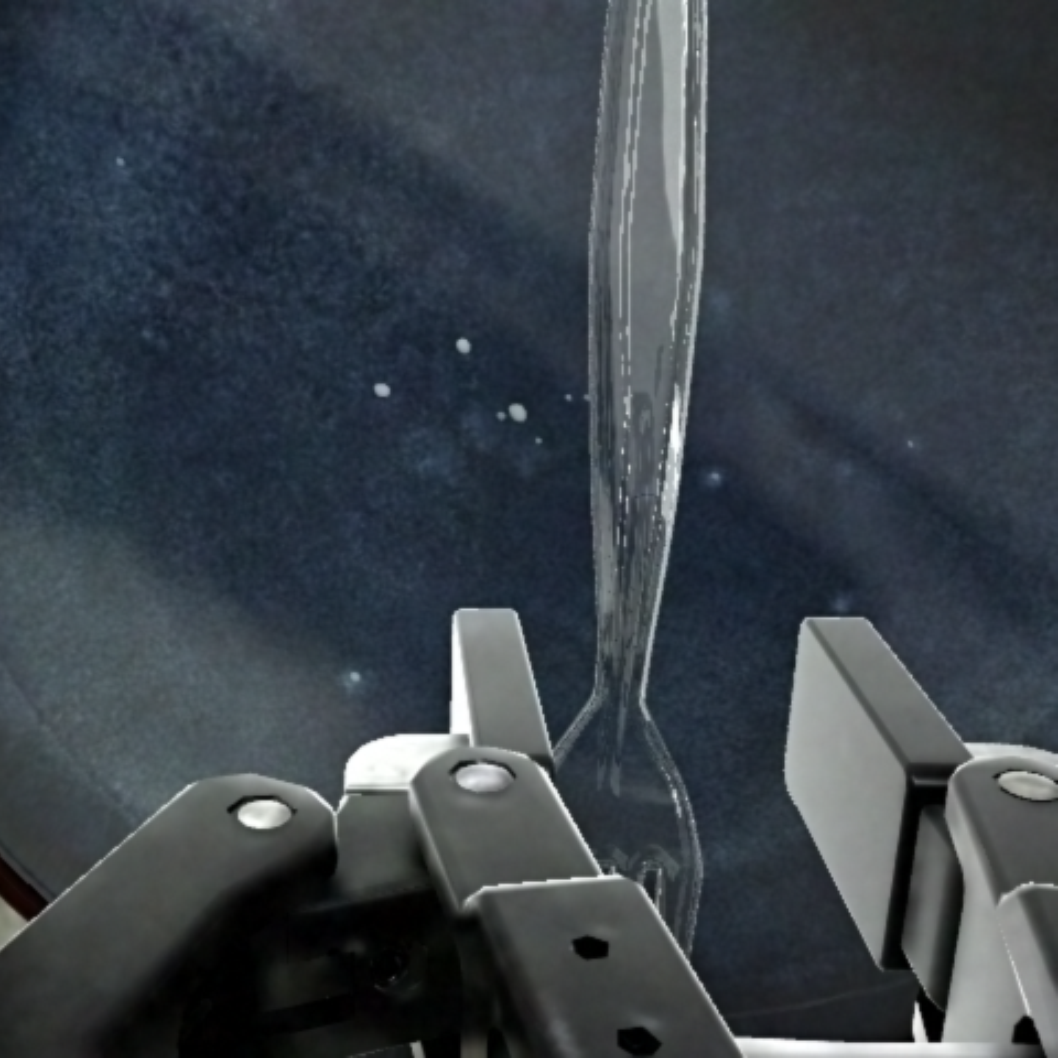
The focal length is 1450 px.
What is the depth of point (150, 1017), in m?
0.10
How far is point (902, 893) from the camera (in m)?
0.13
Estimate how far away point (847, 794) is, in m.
0.14
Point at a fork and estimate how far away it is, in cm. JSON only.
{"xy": [640, 567], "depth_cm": 18.7}
